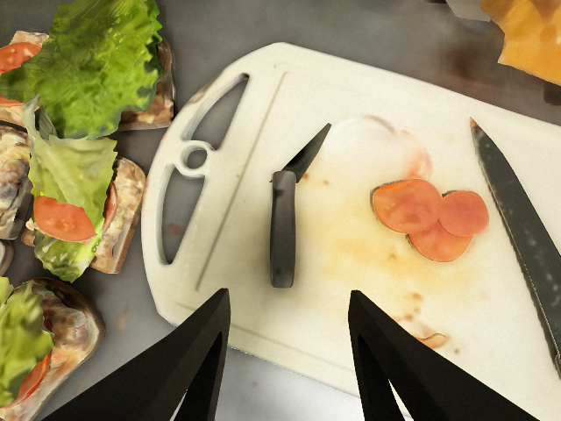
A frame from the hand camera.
lens-to-tomato topped bread seen at [110, 259] distance: 0.243 m
Up or down in image to aim the jaws at the surface at [73, 119]: up
horizontal and vertical end effector correction for the surface at [52, 305]: 0.183 m to the left / 0.088 m down
the pale green lettuce seen at [73, 182] along-axis distance ahead of gripper: 0.129 m
